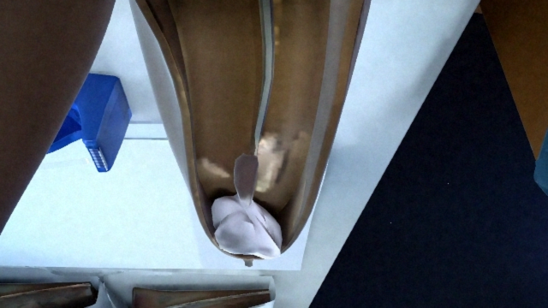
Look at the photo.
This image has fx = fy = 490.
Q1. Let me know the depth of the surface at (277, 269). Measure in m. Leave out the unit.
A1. 0.984

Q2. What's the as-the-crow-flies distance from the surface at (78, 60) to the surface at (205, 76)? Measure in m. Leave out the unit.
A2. 0.174

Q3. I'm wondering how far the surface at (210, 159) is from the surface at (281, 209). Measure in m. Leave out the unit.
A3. 0.053

